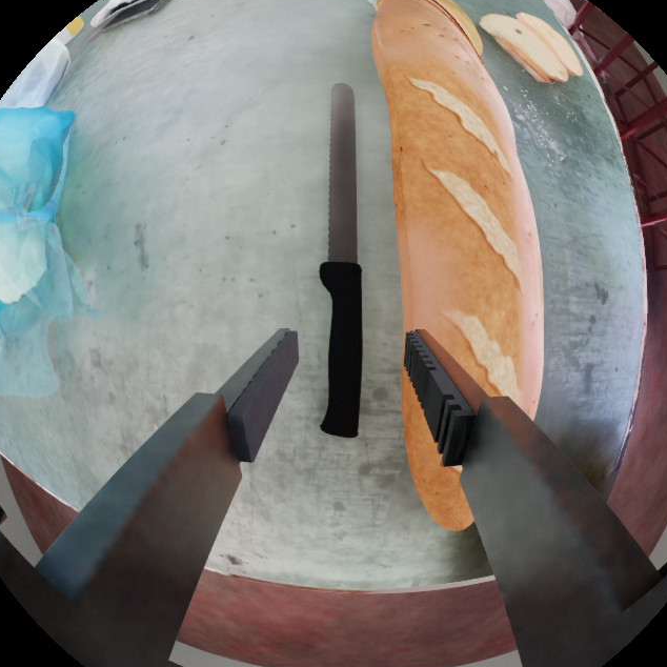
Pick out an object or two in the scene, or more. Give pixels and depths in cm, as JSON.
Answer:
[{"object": "blue plastic bag", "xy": [29, 365], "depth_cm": 18.7}, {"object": "dark red metal rack", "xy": [644, 216], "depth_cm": 58.7}, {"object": "black handled bread knife", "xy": [345, 259], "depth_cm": 19.0}]

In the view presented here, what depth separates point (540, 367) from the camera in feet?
0.508

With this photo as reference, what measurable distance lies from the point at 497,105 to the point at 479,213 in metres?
0.119

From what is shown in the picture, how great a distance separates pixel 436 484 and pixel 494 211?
0.160 metres

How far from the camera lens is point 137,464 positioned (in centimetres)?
2.7

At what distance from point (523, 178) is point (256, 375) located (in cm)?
20.7

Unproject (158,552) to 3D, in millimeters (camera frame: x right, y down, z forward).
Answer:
(-21, 25, 22)

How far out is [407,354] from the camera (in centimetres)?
9.1

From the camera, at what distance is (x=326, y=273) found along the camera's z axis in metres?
0.186

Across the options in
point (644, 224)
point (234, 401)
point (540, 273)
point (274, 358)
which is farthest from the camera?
point (644, 224)

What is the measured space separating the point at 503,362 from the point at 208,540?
0.487 ft

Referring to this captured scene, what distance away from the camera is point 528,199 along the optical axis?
0.148 meters

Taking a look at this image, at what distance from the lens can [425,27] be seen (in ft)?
0.400

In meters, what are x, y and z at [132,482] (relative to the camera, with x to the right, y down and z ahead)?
(-0.023, 0.017, 0.024)

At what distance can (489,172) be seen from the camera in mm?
127

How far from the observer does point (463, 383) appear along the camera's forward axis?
0.186 feet

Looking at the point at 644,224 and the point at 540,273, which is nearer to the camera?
the point at 540,273

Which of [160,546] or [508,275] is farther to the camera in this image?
[508,275]
